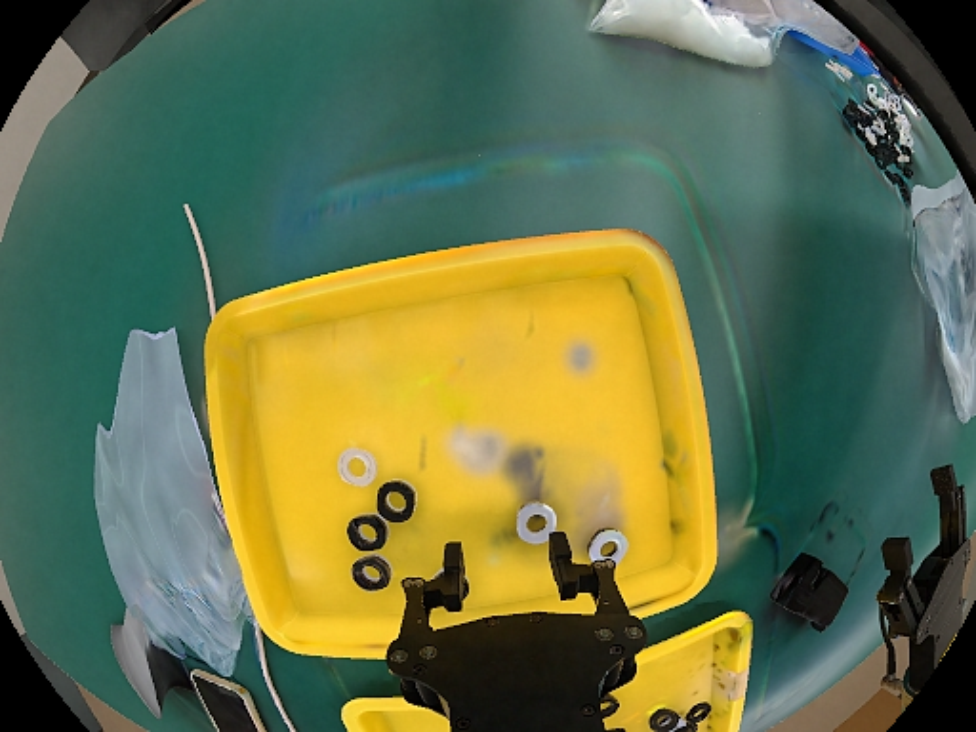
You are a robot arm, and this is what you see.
Robot, how far are your fingertips from the translucent plastic bag @ (199, 578)? Answer: 236 millimetres
What is the current distance between the fingertips and the white washer @ (349, 479)? Answer: 119 millimetres
The gripper should point straight at the spot at (368, 466). How far must it move in each in-plane direction? Answer: left: 85 millimetres, up: 14 millimetres
What's the sideways correction so the jaws line up with the spot at (519, 538)? Answer: right: 14 millimetres
quick check: the spot at (311, 401) left or right of the tool tip Answer: left
